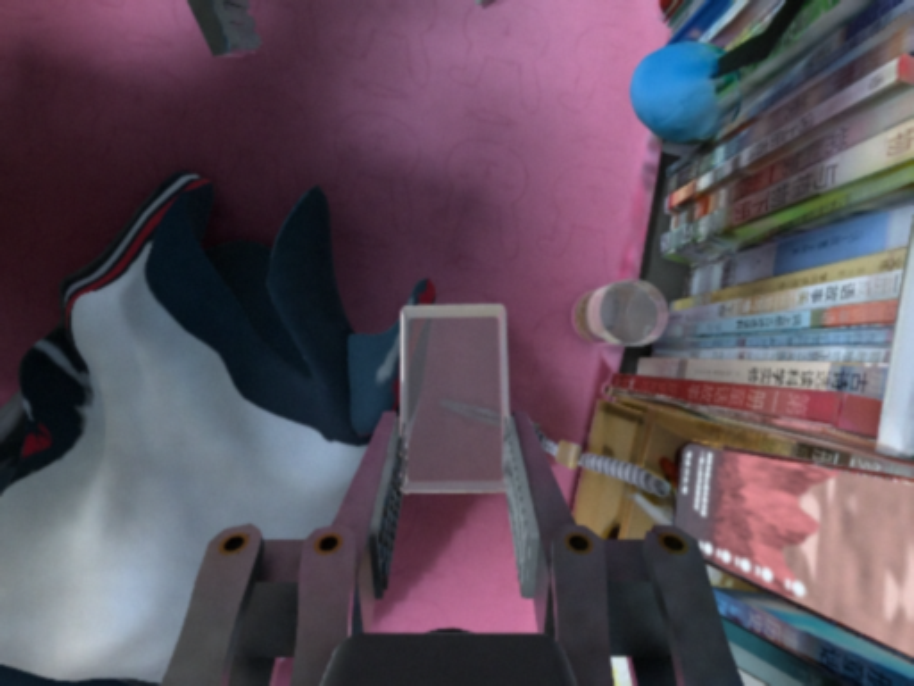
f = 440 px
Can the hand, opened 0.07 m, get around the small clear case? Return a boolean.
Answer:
True
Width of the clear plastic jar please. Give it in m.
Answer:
0.051 m
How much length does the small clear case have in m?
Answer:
0.061 m
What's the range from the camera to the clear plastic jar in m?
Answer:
0.354 m
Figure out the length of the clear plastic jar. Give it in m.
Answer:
0.079 m
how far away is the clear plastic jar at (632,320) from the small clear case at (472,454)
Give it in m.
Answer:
0.258 m
